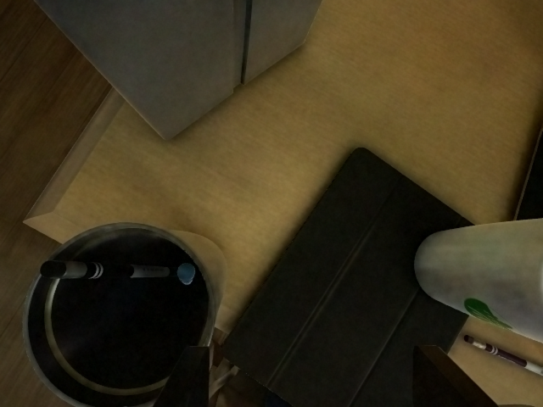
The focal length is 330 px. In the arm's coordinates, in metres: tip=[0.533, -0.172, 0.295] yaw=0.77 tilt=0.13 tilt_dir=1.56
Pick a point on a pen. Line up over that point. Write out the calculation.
Pen: pixel (62, 265)
Going straight down, the gripper lands at: (264, 283)
Gap right in the image ≈ -0.095 m
Gap up in the image ≈ 0.032 m
Image right, in the arm's axes = (cos(yaw), sin(yaw)) = (cos(0.77), sin(0.77)) = (0.718, 0.696)
Image up, in the arm's axes = (-sin(yaw), cos(yaw)) = (-0.696, 0.718)
Move = gap right · image right + gap up · image up = -0.095 · (0.718, 0.696) + 0.032 · (-0.696, 0.718) = (-0.090, -0.043) m
Goal = tip + move = (0.533, -0.172) + (-0.090, -0.043) = (0.443, -0.215) m
Length of the move = √((-0.090)² + (-0.043)²) = 0.100 m
Lined up before the move (within 0.02 m)? 0.100 ≥ 0.02, so no
